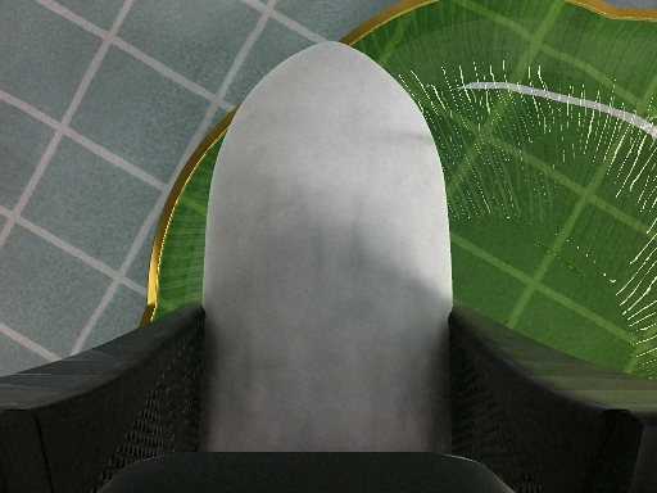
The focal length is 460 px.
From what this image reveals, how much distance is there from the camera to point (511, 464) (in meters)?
0.064

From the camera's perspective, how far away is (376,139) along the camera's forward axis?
8.4 centimetres

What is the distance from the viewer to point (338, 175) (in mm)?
82

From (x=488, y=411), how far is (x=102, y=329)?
6.20 inches

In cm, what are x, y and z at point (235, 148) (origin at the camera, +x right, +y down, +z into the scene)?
(-1.8, -1.9, 9.0)

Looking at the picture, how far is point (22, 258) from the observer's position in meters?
0.183

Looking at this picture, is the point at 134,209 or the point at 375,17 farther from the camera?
the point at 134,209

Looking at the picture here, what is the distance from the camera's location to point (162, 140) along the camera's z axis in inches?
7.16

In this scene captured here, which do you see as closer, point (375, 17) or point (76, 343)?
point (375, 17)

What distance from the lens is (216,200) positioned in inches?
3.68

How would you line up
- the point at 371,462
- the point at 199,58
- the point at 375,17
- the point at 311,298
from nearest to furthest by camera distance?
the point at 371,462
the point at 311,298
the point at 375,17
the point at 199,58

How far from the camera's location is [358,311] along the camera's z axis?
0.082 m

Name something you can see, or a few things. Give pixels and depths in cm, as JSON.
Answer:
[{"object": "white radish", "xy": [304, 353], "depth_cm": 8.1}]

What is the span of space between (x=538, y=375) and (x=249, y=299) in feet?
0.161

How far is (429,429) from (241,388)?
35mm

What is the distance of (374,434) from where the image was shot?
80 mm

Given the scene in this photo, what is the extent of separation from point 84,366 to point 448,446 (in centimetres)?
6.6

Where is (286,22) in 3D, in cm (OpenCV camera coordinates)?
(-1.6, -8.6, 17.9)
